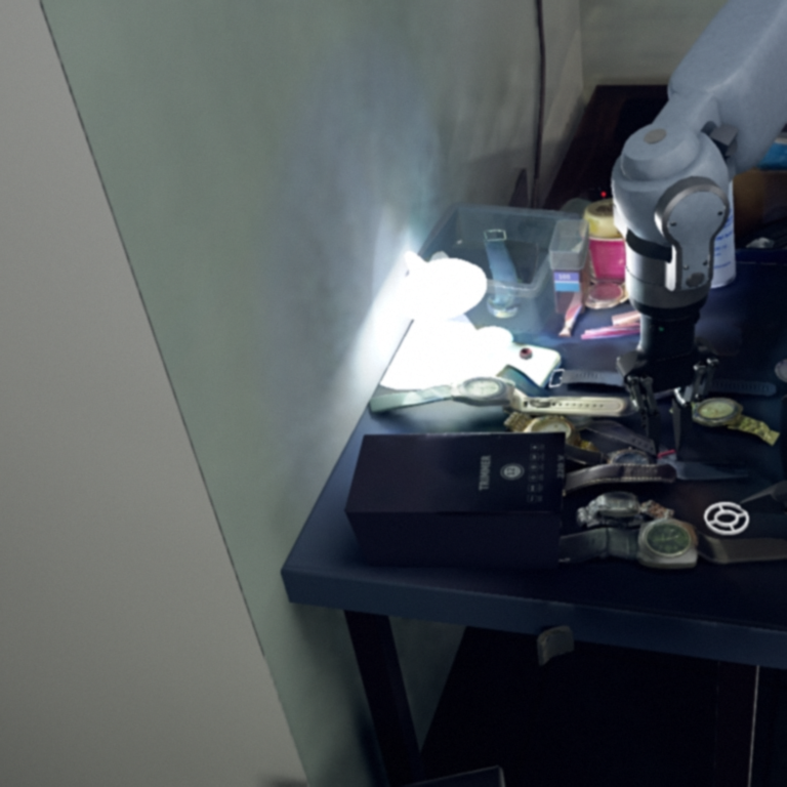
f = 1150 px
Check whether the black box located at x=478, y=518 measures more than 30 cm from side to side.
No.
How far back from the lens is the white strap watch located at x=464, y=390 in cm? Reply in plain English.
The camera sees the white strap watch located at x=464, y=390 at a depth of 121.1 cm.
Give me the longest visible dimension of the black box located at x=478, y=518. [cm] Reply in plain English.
The maximum extent of the black box located at x=478, y=518 is roughly 19.5 cm.
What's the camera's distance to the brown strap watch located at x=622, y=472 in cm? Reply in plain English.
The camera's distance to the brown strap watch located at x=622, y=472 comes out to 111.3 cm.
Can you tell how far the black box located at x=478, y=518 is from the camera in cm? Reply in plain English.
Relative to the camera, the black box located at x=478, y=518 sits at a depth of 102.6 cm.
